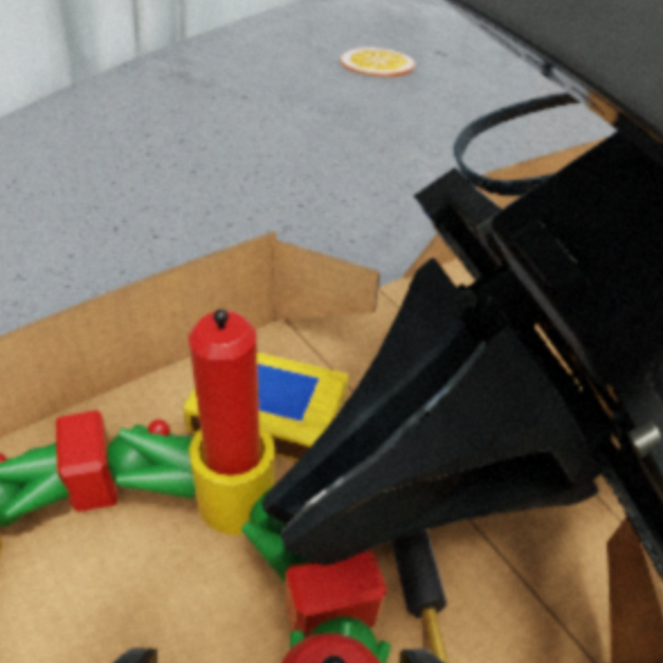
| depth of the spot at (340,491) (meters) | 0.15 |
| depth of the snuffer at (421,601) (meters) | 0.18 |
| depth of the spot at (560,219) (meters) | 0.13 |
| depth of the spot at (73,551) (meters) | 0.19 |
